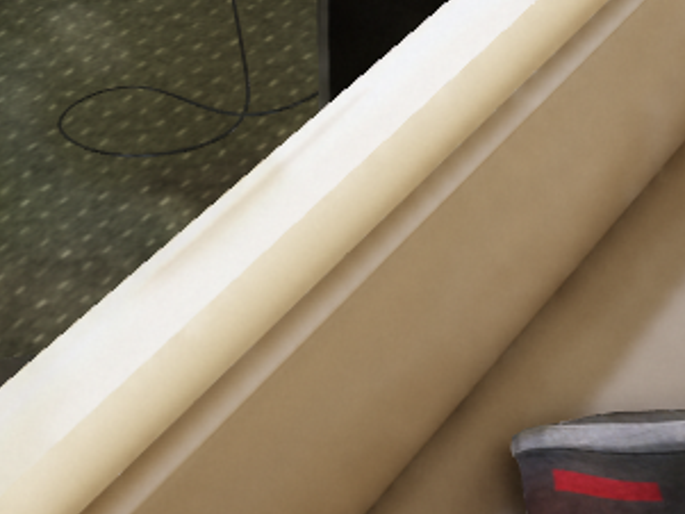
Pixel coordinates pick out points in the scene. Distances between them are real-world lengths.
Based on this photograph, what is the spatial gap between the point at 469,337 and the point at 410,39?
8.9 cm

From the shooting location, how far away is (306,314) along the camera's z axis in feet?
0.98

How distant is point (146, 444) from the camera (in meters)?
0.28

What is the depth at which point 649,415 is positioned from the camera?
38.4 centimetres

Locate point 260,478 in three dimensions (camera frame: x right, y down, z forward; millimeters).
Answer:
(-18, 48, 305)

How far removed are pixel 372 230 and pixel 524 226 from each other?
0.242ft

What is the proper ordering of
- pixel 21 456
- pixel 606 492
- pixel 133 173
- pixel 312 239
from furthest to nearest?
pixel 133 173
pixel 606 492
pixel 312 239
pixel 21 456

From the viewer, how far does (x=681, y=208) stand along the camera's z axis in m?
0.45

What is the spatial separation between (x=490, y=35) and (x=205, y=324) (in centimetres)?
10.7

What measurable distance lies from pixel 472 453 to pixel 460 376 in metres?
0.02

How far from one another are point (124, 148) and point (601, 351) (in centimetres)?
94.9

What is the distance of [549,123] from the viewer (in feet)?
1.17

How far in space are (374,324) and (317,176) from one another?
0.04 meters

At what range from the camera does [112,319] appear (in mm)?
271

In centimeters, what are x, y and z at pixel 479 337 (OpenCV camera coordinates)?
(3.7, 2.2, 38.5)

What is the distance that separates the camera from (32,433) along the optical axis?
25.2 centimetres

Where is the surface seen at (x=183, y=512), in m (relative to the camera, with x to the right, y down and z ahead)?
(-0.032, 0.051, 0.281)

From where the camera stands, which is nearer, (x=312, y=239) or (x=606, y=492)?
(x=312, y=239)

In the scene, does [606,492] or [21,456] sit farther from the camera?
[606,492]

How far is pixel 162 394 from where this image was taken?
10.78 inches

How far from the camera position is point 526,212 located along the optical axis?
14.69 inches

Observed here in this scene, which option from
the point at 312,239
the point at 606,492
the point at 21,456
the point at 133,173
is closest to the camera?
the point at 21,456

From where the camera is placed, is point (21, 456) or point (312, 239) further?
point (312, 239)
